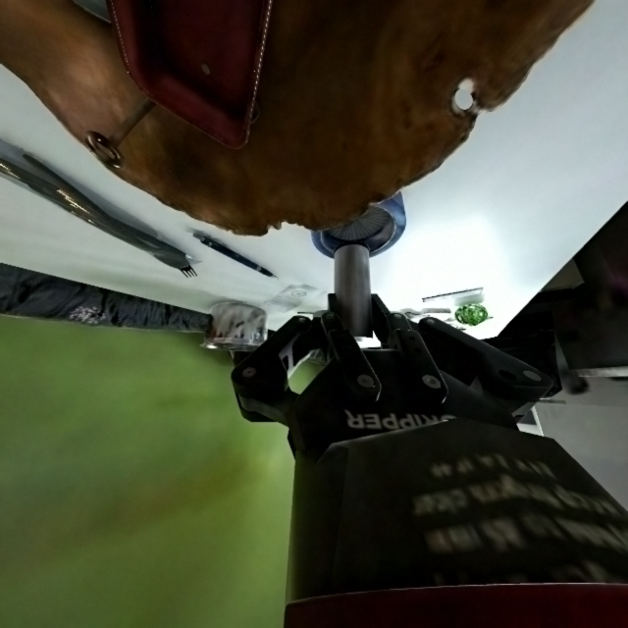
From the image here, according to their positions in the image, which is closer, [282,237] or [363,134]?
[363,134]

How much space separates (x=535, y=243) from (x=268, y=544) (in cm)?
199.4

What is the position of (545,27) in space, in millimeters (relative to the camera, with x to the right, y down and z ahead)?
(82, -102, 67)

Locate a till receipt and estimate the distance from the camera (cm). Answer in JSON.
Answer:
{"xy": [286, 300], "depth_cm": 46.3}

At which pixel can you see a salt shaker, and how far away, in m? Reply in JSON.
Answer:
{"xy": [345, 279], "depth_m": 0.153}

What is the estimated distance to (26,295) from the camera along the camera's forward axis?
546 millimetres

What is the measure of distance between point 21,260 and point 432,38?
572 millimetres

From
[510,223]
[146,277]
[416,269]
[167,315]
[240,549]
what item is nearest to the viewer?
[510,223]

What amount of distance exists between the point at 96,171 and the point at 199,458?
4.246ft

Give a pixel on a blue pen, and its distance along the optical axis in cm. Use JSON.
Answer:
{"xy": [238, 258], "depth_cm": 28.0}

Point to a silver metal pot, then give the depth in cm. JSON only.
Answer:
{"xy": [246, 332], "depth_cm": 46.0}

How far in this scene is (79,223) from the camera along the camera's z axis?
0.23 meters

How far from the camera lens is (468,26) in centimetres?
7.2

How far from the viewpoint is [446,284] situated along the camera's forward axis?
37.4 centimetres

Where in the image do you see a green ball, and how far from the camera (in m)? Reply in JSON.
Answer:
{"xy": [468, 317], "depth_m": 0.458}

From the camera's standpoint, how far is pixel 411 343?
9.1 cm

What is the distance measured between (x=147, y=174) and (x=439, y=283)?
0.43 m

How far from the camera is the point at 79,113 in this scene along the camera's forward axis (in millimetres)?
100

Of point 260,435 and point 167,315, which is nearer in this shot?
point 167,315

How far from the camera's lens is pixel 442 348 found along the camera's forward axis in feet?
0.39

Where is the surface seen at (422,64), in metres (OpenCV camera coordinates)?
(0.047, -0.108, 0.082)

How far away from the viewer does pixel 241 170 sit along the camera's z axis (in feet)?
0.46
